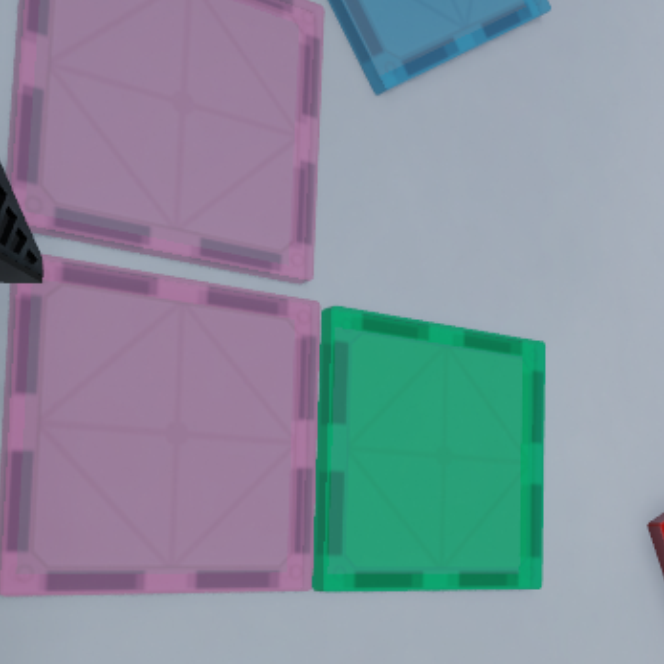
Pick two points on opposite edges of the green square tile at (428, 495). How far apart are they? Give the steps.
Real size ≈ 7.5 cm
Opposite edges: (427, 590), (431, 321)
Size in the image = √((431 - 427)² + (590 - 321)²) = 269 px
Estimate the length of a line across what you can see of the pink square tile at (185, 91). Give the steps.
Real size ≈ 7.6 cm
Opposite edges: (13, 79), (321, 101)
Size in the image = √((321 - 13)² + (101 - 79)²) = 309 px
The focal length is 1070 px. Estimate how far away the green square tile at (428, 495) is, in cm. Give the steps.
Distance from the camera = focal length · real size / size in the image = 1070 · 7.5 / 269 = 29.8 cm
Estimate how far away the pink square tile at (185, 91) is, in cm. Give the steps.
Distance from the camera = focal length · real size / size in the image = 1070 · 7.6 / 309 = 26.3 cm
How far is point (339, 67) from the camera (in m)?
0.294
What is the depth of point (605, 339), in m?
0.351
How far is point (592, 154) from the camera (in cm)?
35.3
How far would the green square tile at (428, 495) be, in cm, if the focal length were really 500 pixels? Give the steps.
Distance from the camera = focal length · real size / size in the image = 500 · 7.5 / 269 = 13.9 cm
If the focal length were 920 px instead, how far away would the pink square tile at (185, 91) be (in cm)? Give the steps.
Distance from the camera = focal length · real size / size in the image = 920 · 7.6 / 309 = 22.6 cm
